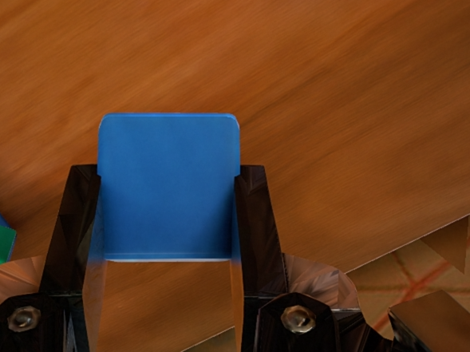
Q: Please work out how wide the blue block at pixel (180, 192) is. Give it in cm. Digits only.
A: 2.6
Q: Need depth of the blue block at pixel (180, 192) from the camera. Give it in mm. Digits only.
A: 125
